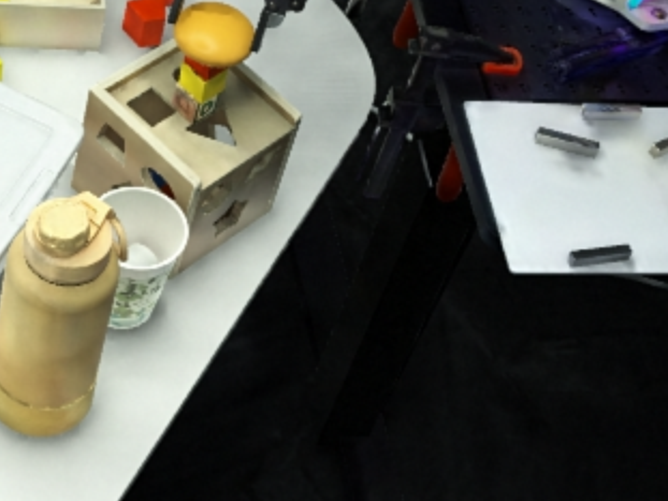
The distance separating the yellow-orange round disc near (233, 31) and pixel (486, 452) is roughly 3.6 ft.
From the camera's viewpoint, the farther of pixel (654, 495) and pixel (155, 93) is pixel (654, 495).
Of the two, the yellow-orange round disc near (233, 31) and pixel (144, 476), the one nearest the camera is the yellow-orange round disc near (233, 31).
Pixel (490, 166) is at a depth of 5.5 ft.
The z-distance from the camera to pixel (321, 340) is 8.1 ft.
The real-world distance between pixel (321, 340) and pixel (654, 495) is approximately 1.7 ft.
